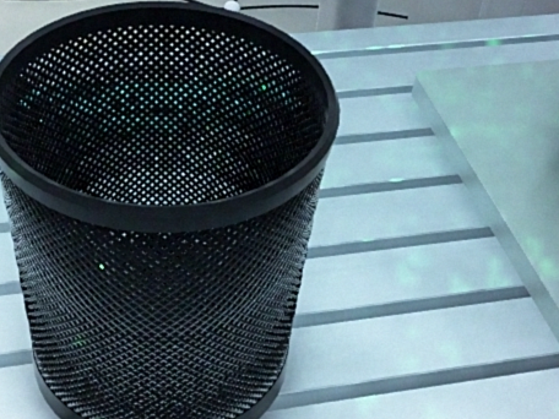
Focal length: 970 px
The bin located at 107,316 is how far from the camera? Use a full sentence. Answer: From the viewpoint of this photo, the bin located at 107,316 is 23.0cm away.
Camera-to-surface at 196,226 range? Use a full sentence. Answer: The surface at 196,226 lies at roughly 20.6cm from the camera.
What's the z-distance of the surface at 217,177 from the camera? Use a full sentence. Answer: From the lens, the surface at 217,177 is about 29.9cm away.
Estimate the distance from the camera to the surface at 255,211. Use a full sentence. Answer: The camera is separated from the surface at 255,211 by 21.1cm.
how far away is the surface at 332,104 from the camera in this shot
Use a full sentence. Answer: Measured from the camera, the surface at 332,104 is 23.5cm away.
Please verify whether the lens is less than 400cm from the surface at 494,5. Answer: yep
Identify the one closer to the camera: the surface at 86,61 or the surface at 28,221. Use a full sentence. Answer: From the camera's viewpoint, the closer of the surface at 86,61 and the surface at 28,221 is the surface at 28,221.
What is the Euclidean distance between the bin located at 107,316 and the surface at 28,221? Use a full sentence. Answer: The estimated distance from the surface at 28,221 to the bin located at 107,316 is 3.0cm.
